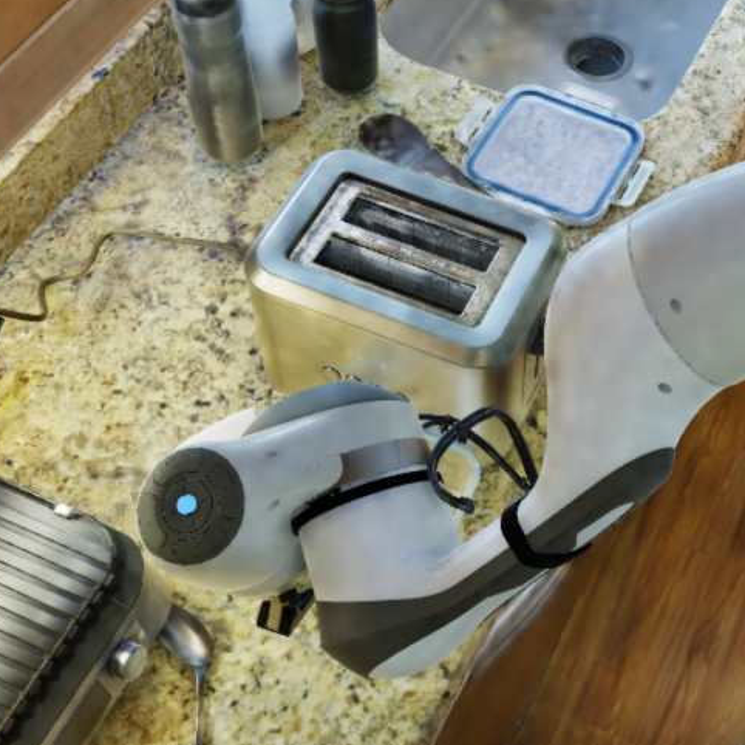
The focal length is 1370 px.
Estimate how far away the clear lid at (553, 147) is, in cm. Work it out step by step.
True size ≈ 22.7 cm
Endpoints: (465, 115), (647, 181)
Apparent size = √((647 − 465)² + (181 − 115)²) = 194 px
Distance from the camera = focal length × true size ÷ apparent size = 1370 × 22.7 ÷ 194 = 160.3 cm
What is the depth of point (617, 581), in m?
2.25
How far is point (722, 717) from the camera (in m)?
2.12
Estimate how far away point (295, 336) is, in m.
1.25
